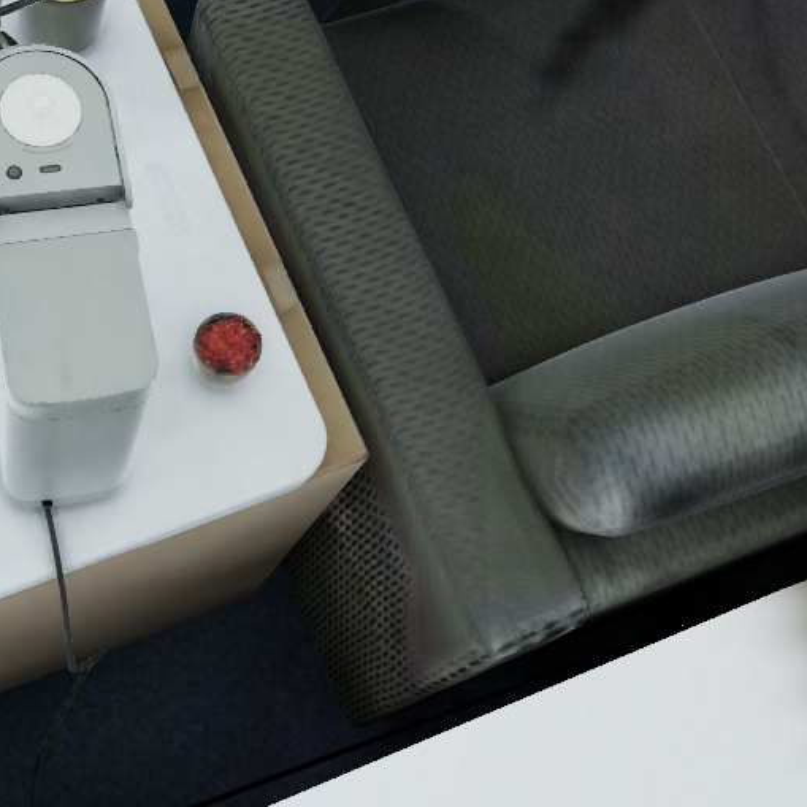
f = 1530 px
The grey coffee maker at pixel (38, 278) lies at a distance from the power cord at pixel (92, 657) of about 0.46 m.
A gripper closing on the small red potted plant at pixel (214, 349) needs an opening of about 0.06 m.
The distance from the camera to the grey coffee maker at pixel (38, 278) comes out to 1.09 m.
